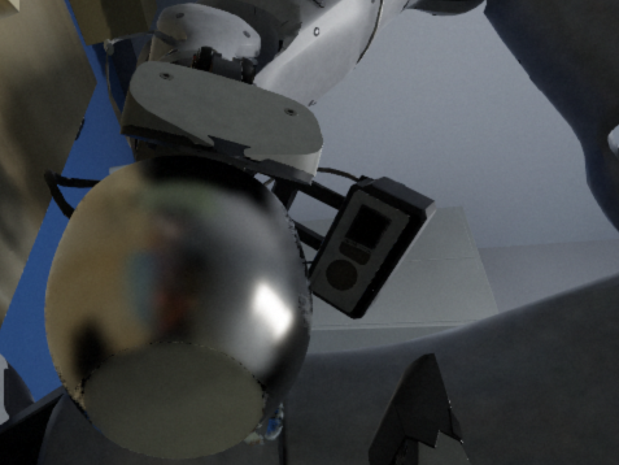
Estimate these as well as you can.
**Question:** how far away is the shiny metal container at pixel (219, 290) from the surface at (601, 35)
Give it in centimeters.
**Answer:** 45.8 cm

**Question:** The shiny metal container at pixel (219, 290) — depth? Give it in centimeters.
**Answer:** 9.8 cm

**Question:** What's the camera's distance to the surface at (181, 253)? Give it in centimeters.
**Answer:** 9.8 cm

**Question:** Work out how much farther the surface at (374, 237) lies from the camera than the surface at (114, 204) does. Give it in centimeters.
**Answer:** 15.9 cm

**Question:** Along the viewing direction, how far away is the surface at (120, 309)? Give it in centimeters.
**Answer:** 9.1 cm

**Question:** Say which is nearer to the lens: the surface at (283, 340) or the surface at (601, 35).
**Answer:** The surface at (283, 340)

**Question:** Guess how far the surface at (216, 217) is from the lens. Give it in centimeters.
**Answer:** 10.8 cm

